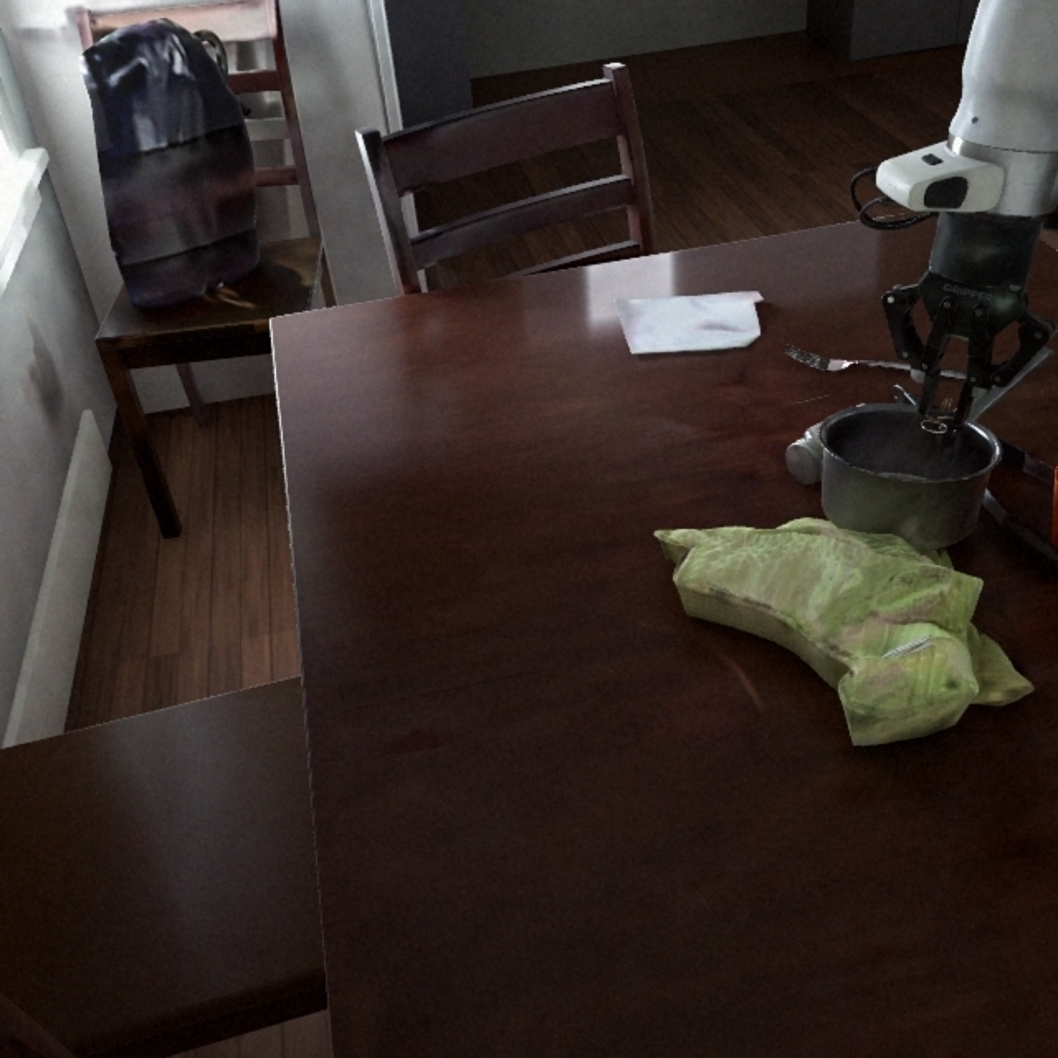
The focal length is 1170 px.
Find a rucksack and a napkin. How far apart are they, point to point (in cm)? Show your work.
Rucksack: at (144, 111), depth: about 207.3 cm
Napkin: at (701, 316), depth: about 142.9 cm
Offset in the image plane: about 101.3 cm
Depth offset = 207.3 - 142.9 = 64.4 cm
Distance = sqrt(offset in the image plane^2 + depth offset^2) = sqrt(101.3^2 + 64.4^2) = 120.0 cm
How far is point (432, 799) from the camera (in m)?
0.857
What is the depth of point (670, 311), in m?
1.448
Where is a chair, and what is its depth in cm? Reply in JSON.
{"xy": [293, 290], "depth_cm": 227.5}
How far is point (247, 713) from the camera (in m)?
1.366
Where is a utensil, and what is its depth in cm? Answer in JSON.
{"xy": [1022, 531], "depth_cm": 101.0}
